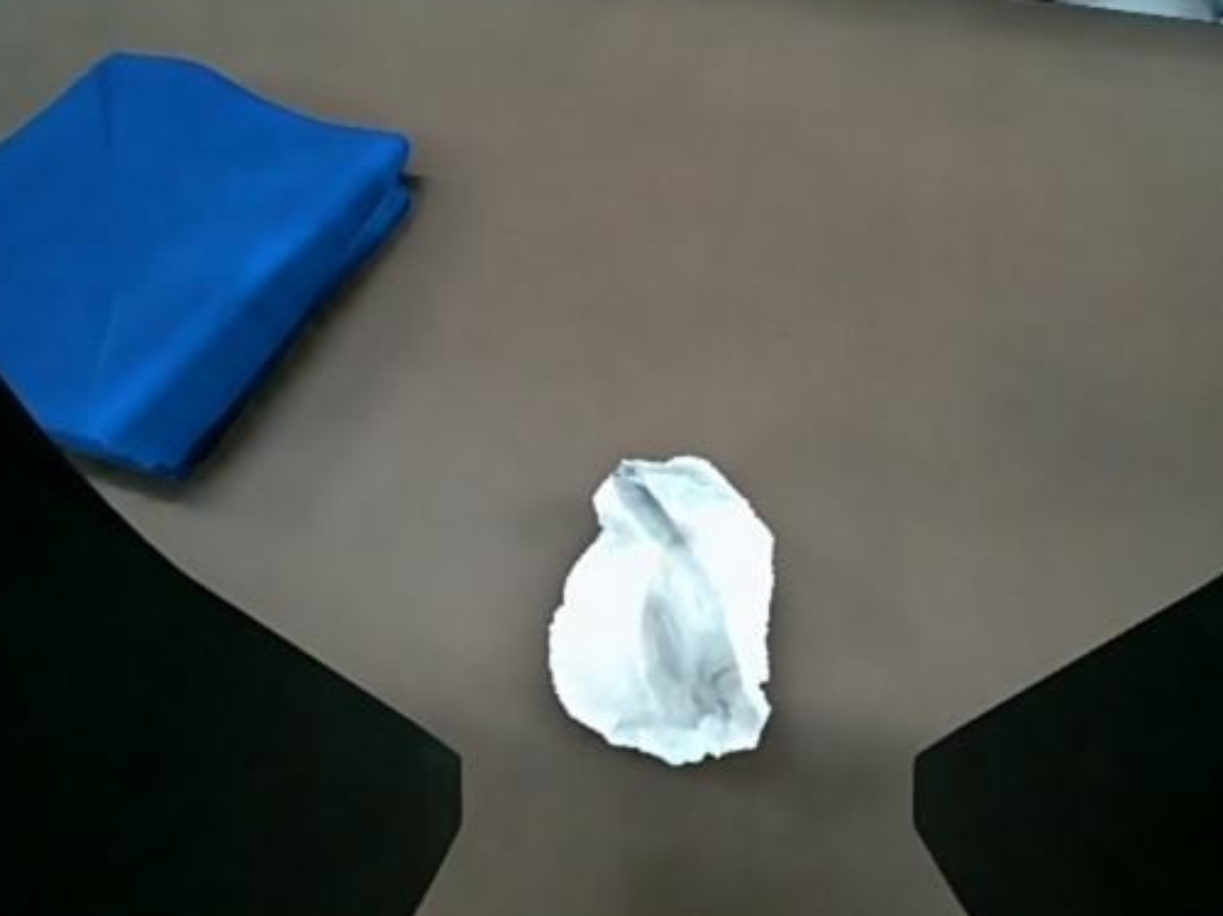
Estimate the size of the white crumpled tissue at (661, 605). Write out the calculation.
Real size ≈ 7.8 cm
Endpoints: (658, 754), (664, 462)
Size in the image = √((664 − 658)² + (754 − 462)²) = 292 px
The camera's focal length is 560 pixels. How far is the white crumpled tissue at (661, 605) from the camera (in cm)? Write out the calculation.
Depth = focal length × real size / size in the image = 560 × 7.8 / 292 = 15.0 cm
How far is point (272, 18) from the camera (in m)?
0.356
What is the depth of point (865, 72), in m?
0.330
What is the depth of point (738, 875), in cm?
15.0
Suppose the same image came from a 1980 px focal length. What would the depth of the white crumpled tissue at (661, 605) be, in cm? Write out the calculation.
Depth = focal length × real size / size in the image = 1980 × 7.8 / 292 = 52.9 cm
